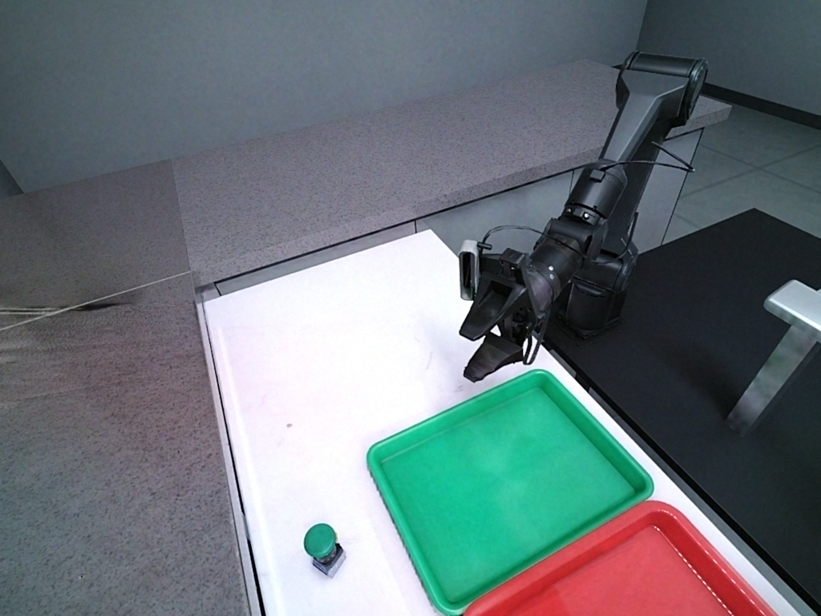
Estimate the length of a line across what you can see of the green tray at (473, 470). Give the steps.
Real span ~ 32.8 cm
Edge pixels: (402, 538), (596, 417)
Span in the image = sqrt((596 - 402)**2 + (538 - 417)**2) = 229 px
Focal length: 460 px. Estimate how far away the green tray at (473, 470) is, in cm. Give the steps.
Depth = focal length * real span / span in the image = 460 * 32.8 / 229 = 65.9 cm
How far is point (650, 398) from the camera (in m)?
0.730
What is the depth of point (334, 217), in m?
1.015
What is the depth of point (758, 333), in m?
0.814
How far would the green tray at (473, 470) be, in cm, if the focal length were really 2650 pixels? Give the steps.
Depth = focal length * real span / span in the image = 2650 * 32.8 / 229 = 379.6 cm
